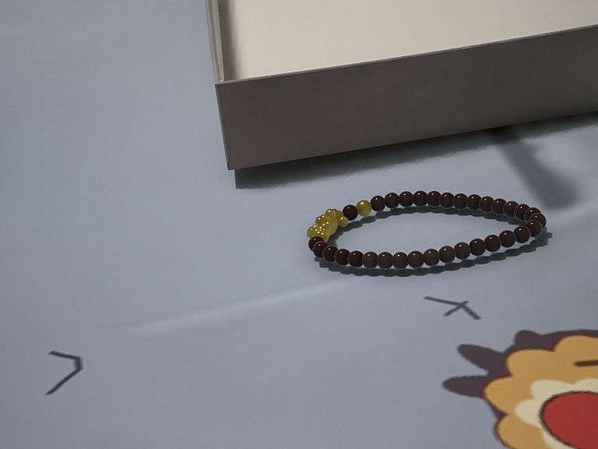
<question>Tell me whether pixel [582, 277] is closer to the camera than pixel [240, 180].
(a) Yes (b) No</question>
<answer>a</answer>
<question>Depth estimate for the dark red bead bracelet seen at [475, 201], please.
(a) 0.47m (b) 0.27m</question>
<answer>a</answer>
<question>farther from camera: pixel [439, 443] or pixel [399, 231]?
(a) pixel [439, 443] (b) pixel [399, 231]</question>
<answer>b</answer>
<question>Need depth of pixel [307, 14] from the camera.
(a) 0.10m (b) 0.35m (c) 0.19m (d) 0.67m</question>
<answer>d</answer>
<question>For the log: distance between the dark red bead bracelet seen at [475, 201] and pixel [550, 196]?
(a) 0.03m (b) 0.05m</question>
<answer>a</answer>
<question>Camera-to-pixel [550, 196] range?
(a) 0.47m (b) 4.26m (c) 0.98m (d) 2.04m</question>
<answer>a</answer>
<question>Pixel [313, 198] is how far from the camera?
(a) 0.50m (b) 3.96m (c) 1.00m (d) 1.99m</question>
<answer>a</answer>
